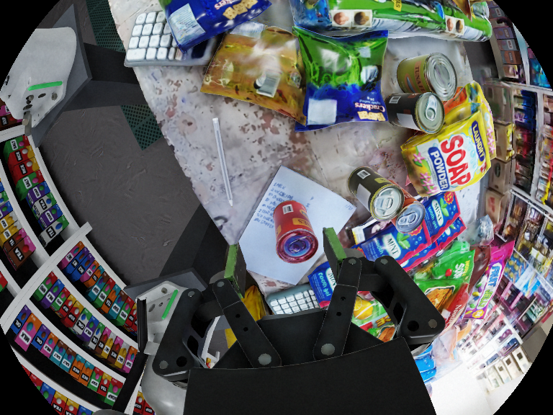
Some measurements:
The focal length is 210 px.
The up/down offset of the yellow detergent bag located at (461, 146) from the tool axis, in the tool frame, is 85 millimeters up.
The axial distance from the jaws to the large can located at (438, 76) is 96 millimeters.
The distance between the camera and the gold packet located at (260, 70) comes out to 202 millimeters.
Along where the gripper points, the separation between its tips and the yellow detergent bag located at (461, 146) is 67 millimeters.
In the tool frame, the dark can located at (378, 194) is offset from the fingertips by 130 millimeters to the right, 5 millimeters up and 80 millimeters forward.
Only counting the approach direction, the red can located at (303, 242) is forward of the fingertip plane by 71 millimeters.
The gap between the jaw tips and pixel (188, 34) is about 251 millimeters.
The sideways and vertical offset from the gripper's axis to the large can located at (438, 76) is 223 millimeters to the right and 178 millimeters up.
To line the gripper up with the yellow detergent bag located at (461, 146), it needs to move 260 millimeters to the right.
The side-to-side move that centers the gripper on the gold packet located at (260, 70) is 16 millimeters to the left.
